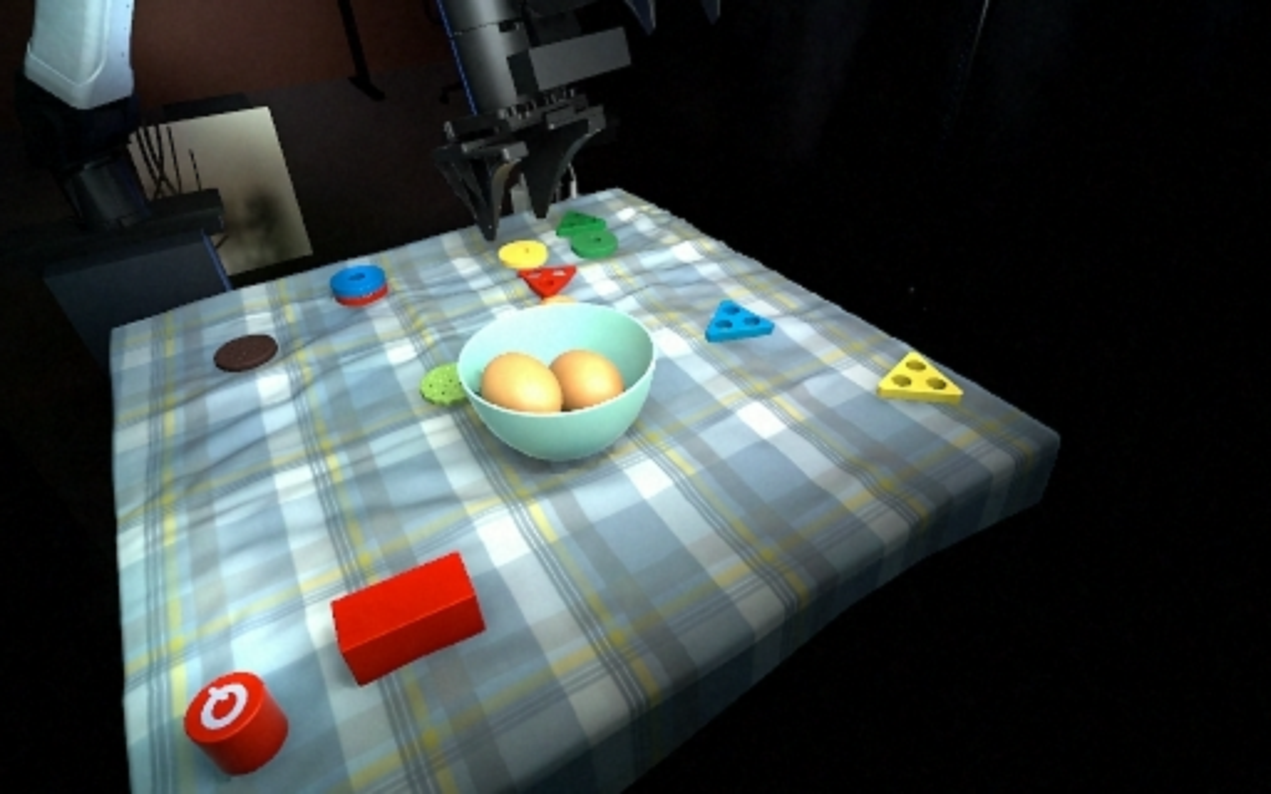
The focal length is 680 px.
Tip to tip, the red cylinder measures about 39 mm.
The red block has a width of 38 mm.
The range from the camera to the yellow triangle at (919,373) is 457 mm.
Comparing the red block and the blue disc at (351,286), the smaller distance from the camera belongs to the red block.
